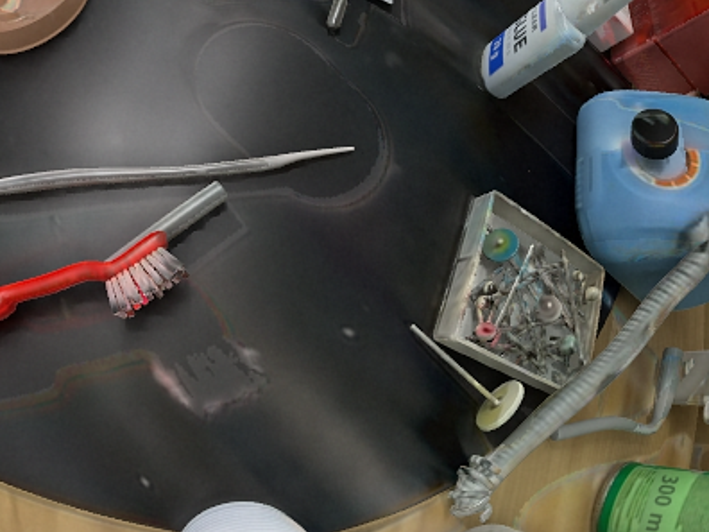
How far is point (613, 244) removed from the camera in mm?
196

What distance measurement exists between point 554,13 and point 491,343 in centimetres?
15.3

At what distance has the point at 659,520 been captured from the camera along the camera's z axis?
0.169 metres

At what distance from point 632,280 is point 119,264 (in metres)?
0.249

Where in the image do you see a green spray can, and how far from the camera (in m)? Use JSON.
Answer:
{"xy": [697, 516], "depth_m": 0.149}

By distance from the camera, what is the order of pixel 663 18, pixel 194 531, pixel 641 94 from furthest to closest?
pixel 663 18, pixel 641 94, pixel 194 531

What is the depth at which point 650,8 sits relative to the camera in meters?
0.249

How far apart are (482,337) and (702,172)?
5.99 inches

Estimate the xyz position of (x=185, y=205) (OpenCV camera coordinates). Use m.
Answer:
(-0.057, -0.020, 0.134)

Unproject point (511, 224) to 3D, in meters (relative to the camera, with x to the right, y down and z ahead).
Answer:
(0.076, -0.019, 0.198)

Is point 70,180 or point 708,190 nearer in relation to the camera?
point 70,180

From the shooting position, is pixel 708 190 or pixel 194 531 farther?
pixel 708 190

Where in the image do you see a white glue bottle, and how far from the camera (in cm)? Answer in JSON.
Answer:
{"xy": [516, 65], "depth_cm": 18.3}

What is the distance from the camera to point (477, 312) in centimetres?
17.4

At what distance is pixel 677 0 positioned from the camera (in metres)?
0.220

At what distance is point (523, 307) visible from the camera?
18.9 centimetres

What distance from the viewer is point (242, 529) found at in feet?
0.346

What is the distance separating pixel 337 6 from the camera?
17.0 centimetres

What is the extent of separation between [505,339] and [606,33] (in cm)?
26.2
